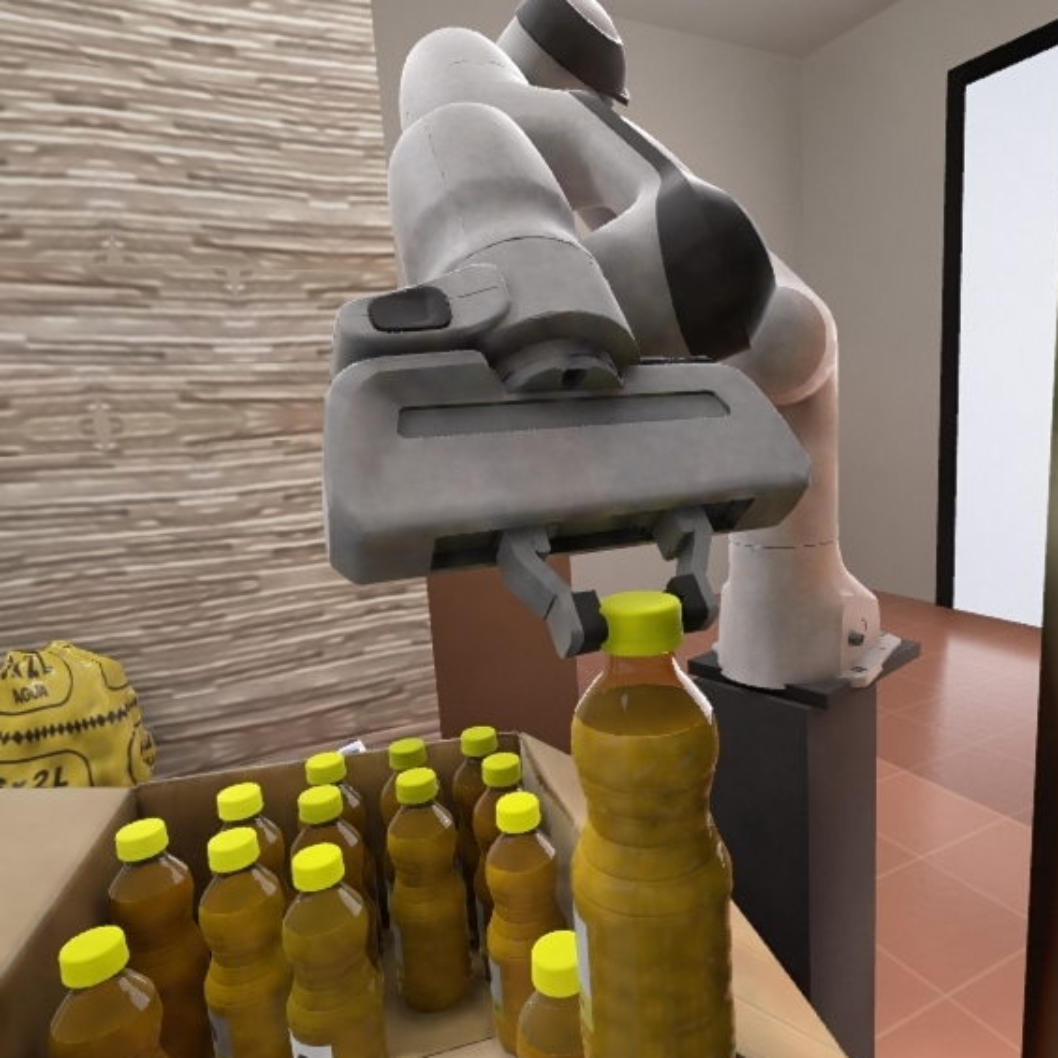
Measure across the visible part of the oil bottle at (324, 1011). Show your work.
Actual span ≈ 6.1 cm
Edge pixels: (286, 1016), (381, 1005)
Span in the image = √((381 − 286)² + (1016 − 1005)²) = 96 px
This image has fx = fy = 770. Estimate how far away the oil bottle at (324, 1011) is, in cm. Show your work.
Depth = focal length × actual span ÷ span in the image = 770 × 6.1 ÷ 96 = 48.9 cm
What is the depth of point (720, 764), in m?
0.824
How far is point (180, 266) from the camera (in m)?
1.197
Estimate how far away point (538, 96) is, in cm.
51.9
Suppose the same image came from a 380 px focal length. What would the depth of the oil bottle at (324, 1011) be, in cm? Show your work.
Depth = focal length × actual span ÷ span in the image = 380 × 6.1 ÷ 96 = 24.1 cm
